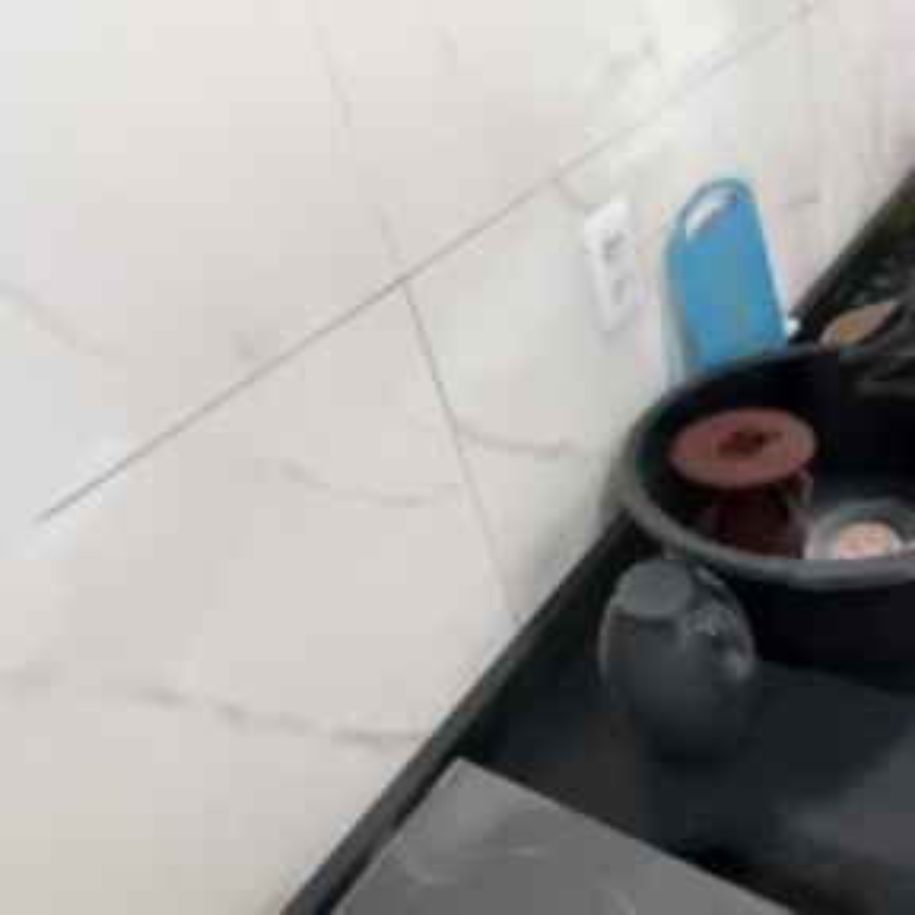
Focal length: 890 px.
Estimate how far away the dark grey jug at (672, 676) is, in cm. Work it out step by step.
True size ≈ 11.5 cm
Opposite edges: (613, 697), (752, 649)
Apparent size = √((752 − 613)² + (697 − 649)²) = 147 px
Distance from the camera = focal length × true size ÷ apparent size = 890 × 11.5 ÷ 147 = 69.6 cm
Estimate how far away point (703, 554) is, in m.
0.739
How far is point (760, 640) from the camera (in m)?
0.801
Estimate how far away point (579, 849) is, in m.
0.634
